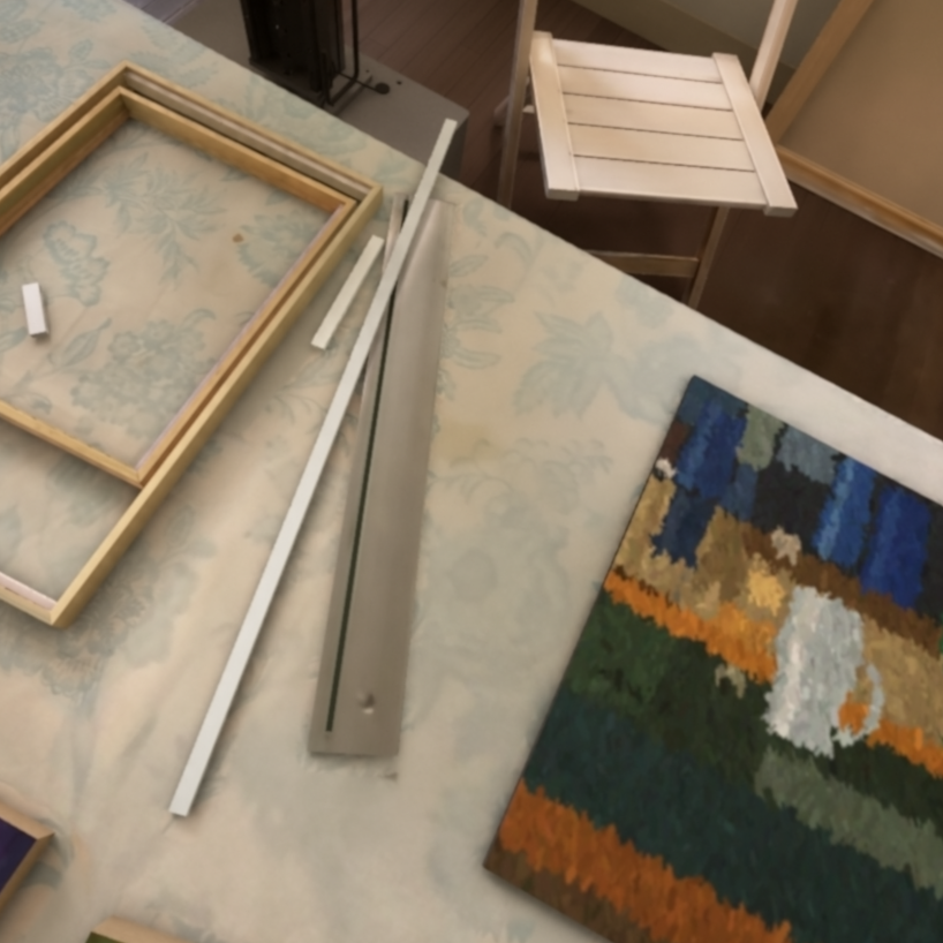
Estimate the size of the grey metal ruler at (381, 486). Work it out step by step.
Physical size ≈ 37.2 cm
Edges: (352, 753), (408, 249)
Size in the image = √((408 − 352)² + (753 − 249)²) = 507 px
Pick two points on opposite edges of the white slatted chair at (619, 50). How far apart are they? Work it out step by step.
Physical size ≈ 47.7 cm
Edges: (516, 35), (773, 73)
Size in the image = √((773 − 516)² + (73 − 35)²) = 260 px
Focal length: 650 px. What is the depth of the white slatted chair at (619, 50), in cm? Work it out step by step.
Distance from the camera = focal length × physical size / size in the image = 650 × 47.7 / 260 = 119.3 cm
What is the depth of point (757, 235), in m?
1.688
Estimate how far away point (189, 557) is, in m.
0.425
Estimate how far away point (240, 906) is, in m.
0.358
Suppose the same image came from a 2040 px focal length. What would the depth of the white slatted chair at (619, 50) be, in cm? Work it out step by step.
Distance from the camera = focal length × physical size / size in the image = 2040 × 47.7 / 260 = 374.3 cm
